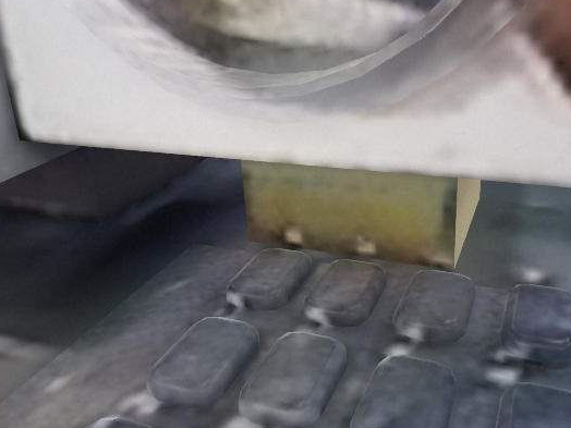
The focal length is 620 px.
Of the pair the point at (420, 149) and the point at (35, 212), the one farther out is the point at (35, 212).
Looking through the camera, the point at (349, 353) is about 0.223 m away.
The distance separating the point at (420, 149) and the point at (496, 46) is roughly 0.036 m.
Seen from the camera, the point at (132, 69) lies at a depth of 0.208 m.
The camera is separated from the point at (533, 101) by 0.161 m.
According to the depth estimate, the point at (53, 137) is 0.234 m from the camera.
